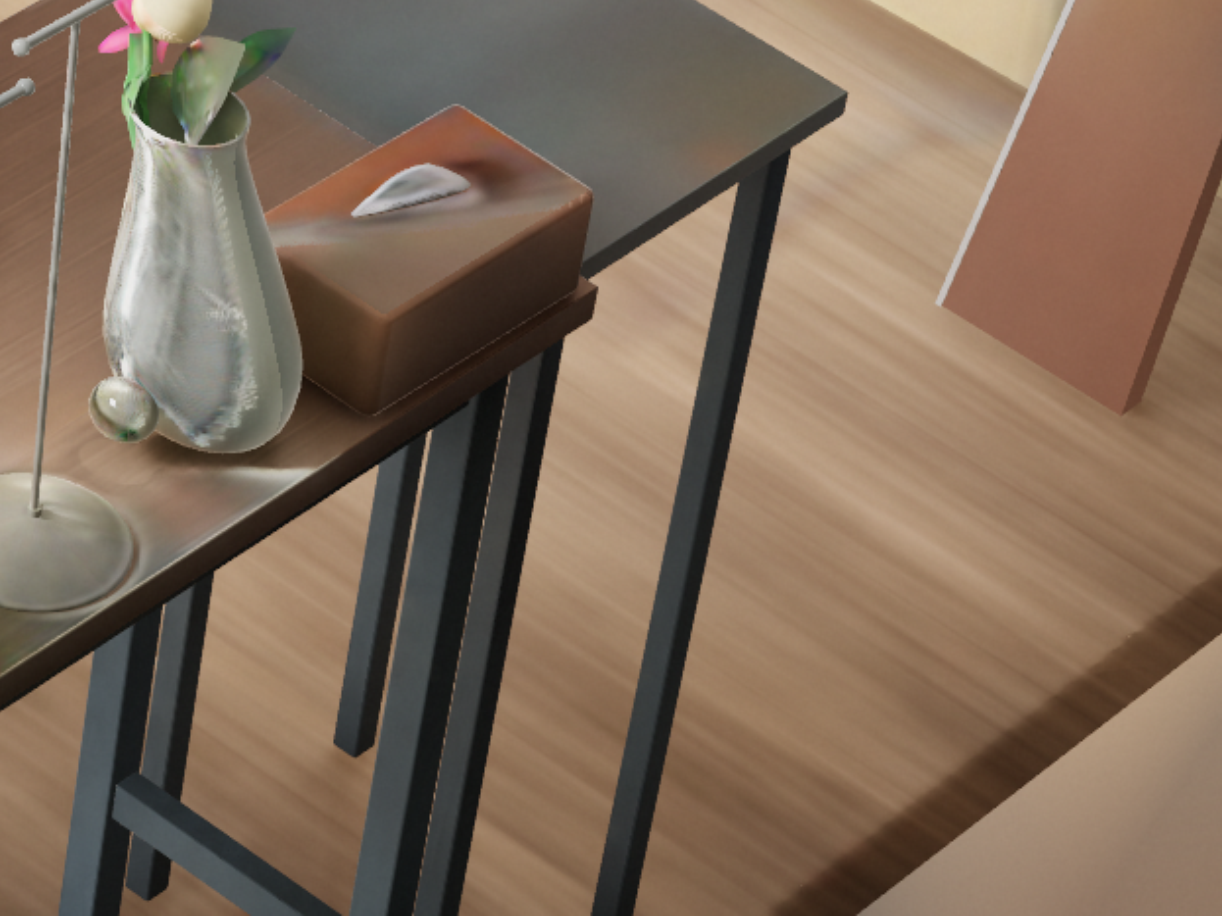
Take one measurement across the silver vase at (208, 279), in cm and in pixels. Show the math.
Real size ≈ 21.0 cm
Edge pixels: (187, 447), (233, 92)
Apparent size = √((233 − 187)² + (447 − 92)²) = 358 px
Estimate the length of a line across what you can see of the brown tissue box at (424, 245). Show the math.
Real size ≈ 13.2 cm
Edge pixels: (367, 153), (486, 345)
Apparent size = √((486 − 367)² + (345 − 153)²) = 226 px
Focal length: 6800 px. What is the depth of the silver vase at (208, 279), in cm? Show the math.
Depth = focal length × real size / apparent size = 6800 × 21.0 / 358 = 398.9 cm
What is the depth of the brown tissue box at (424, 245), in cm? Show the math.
Depth = focal length × real size / apparent size = 6800 × 13.2 / 226 = 397.2 cm
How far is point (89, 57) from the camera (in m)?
4.131
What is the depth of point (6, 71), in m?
4.108
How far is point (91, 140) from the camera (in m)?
4.068
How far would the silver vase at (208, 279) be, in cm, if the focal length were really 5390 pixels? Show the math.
Depth = focal length × real size / apparent size = 5390 × 21.0 / 358 = 316.2 cm
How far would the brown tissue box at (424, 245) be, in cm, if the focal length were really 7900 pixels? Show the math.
Depth = focal length × real size / apparent size = 7900 × 13.2 / 226 = 461.4 cm
